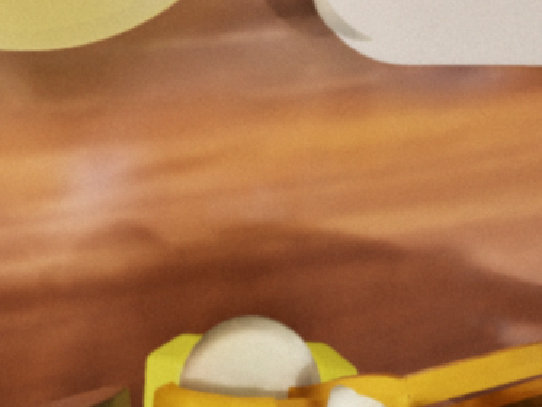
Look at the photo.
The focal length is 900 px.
Estimate how far from the lens the spot at pixel 515,353 is. Answer in a sentence. Measured from the camera, the spot at pixel 515,353 is 11.8 centimetres away.
Along the viewing direction, how far away is the spot at pixel 249,383? Answer in a sentence. The distance between the lens and the spot at pixel 249,383 is 12.8 centimetres.
How far are the spot at pixel 237,358 and the spot at pixel 57,404 from each other? Answer in a sentence. Measured in 3D, the distance from the spot at pixel 237,358 to the spot at pixel 57,404 is 3.6 centimetres.
